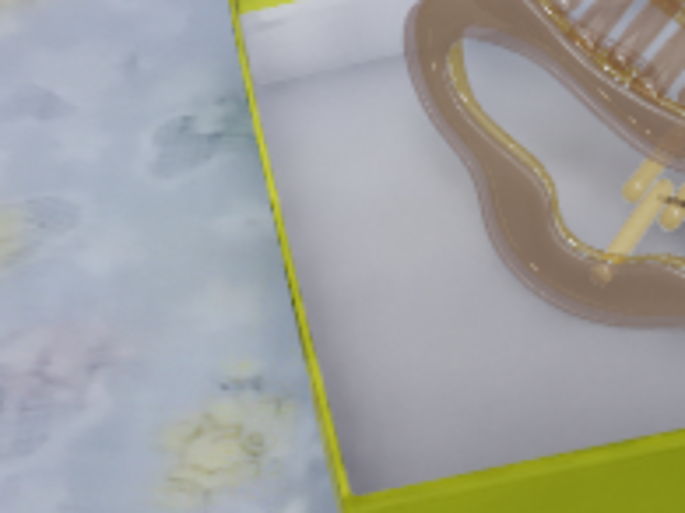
<question>So how far away from us is pixel (219, 240) in this picture? (in inches) Number only.</question>
<answer>12.4</answer>
<question>So how far away from us is pixel (419, 145) in this picture? (in inches) Number only.</question>
<answer>12.9</answer>
<question>So how far away from us is pixel (254, 377) in this picture? (in inches) Number only.</question>
<answer>11.2</answer>
<question>So how far away from us is pixel (346, 423) in this picture? (in inches) Number only.</question>
<answer>10.6</answer>
<question>So how far away from us is pixel (166, 328) in this picture? (in inches) Number only.</question>
<answer>11.7</answer>
<question>So how far away from us is pixel (349, 258) in this picture? (in inches) Number only.</question>
<answer>11.9</answer>
<question>What depth would a depth sensor at the camera report for pixel (254, 244)? (in inches) Number only.</question>
<answer>12.3</answer>
